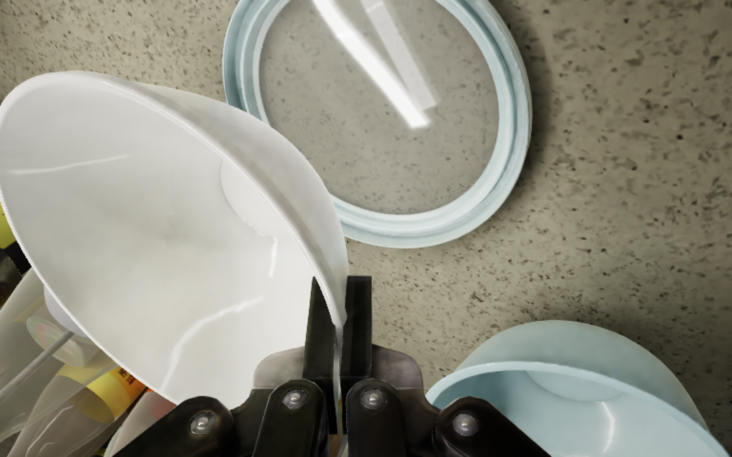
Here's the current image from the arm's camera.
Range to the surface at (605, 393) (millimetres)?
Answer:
Approx. 397 mm
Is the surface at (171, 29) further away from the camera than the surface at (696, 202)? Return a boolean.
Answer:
True
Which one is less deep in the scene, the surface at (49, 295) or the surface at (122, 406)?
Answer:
The surface at (49, 295)
